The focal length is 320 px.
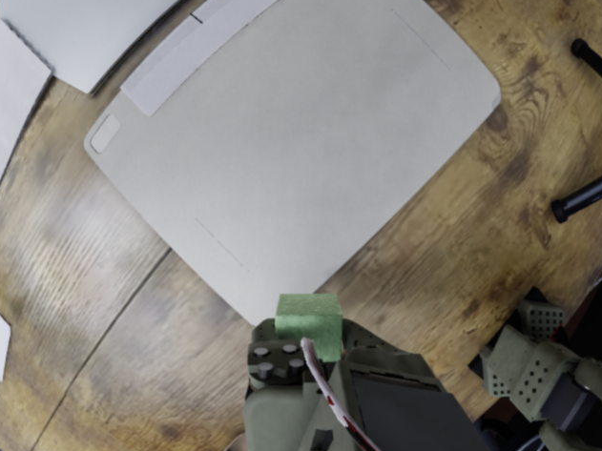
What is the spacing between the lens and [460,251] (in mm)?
239

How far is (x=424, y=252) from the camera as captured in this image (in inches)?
9.40

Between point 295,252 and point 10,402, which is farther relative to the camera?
point 10,402

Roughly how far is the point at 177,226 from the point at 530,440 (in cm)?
53.0

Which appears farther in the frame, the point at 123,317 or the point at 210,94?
the point at 123,317

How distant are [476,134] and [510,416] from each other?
4.445ft

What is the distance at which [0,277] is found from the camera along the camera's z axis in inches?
9.30

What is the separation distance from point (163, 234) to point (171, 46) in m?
0.143

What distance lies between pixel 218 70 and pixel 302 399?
0.698 feet

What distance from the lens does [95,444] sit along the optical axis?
26.5 cm

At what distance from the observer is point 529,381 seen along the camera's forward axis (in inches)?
6.35

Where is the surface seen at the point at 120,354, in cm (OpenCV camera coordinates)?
(-16.8, 11.9, 24.7)

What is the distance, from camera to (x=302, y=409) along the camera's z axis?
0.259ft

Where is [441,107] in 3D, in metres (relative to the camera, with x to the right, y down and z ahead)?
(0.105, -0.089, 0.212)

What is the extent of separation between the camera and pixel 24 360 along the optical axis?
0.819 ft

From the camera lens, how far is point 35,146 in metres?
0.220

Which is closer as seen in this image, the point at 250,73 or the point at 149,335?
the point at 250,73
